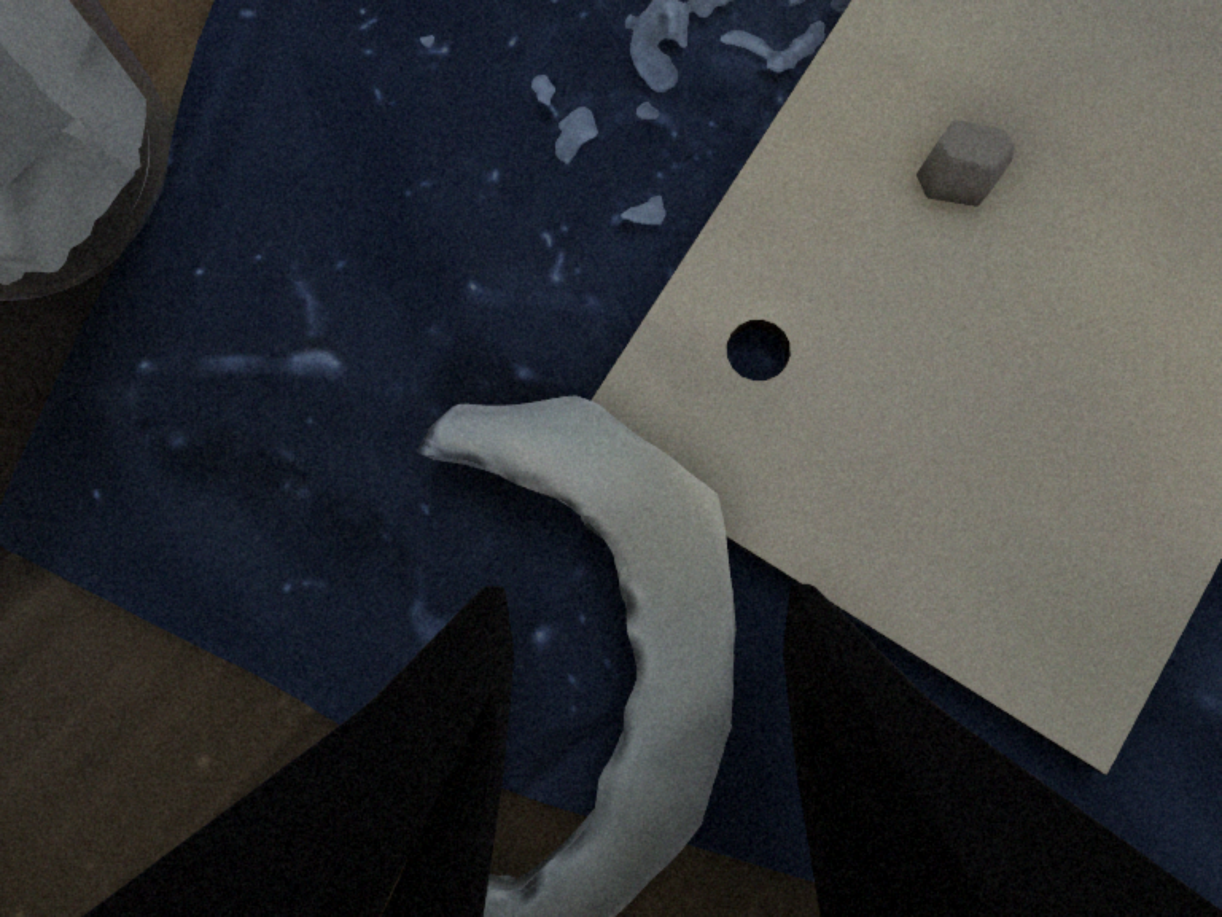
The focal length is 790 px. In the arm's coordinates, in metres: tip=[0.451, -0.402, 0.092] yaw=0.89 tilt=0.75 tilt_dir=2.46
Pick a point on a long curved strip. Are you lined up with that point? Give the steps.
Long curved strip: pixel (686, 572)
Going straight down, the gripper lands at: (647, 616)
Offset right in the picture ≈ 0.005 m
Offset up in the picture ≈ 0.007 m
Picture right, in the arm's axes = (cos(yaw), sin(yaw)) = (cos(0.89), sin(0.89)) = (0.629, 0.777)
Picture up, in the arm's axes = (-sin(yaw), cos(yaw)) = (-0.777, 0.629)
Move = offset right · picture right + offset up · picture up = 0.005 · (0.629, 0.777) + 0.007 · (-0.777, 0.629) = (-0.002, 0.008) m
Goal = tip + move = (0.451, -0.402) + (-0.002, 0.008) = (0.449, -0.394) m
Length of the move = √((-0.002)² + 0.008²) = 0.008 m
Lined up (within 0.02 m)? 0.008 < 0.02, so yes
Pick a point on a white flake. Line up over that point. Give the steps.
White flake: pixel (659, 19)
Going straight down, the gripper lands at: (647, 616)
Offset right in the picture ≈ 0.004 m
Offset up in the picture ≈ 0.108 m
Picture right, in the arm's axes = (cos(yaw), sin(yaw)) = (cos(0.89), sin(0.89)) = (0.629, 0.777)
Picture up, in the arm's axes = (-sin(yaw), cos(yaw)) = (-0.777, 0.629)
Move = offset right · picture right + offset up · picture up = 0.004 · (0.629, 0.777) + 0.108 · (-0.777, 0.629) = (-0.081, 0.071) m
Goal = tip + move = (0.451, -0.402) + (-0.081, 0.071) = (0.370, -0.331) m
Length of the move = √((-0.081)² + 0.071²) = 0.108 m
Lined up before moving (within 0.02 m)? 0.108 ≥ 0.02, so no
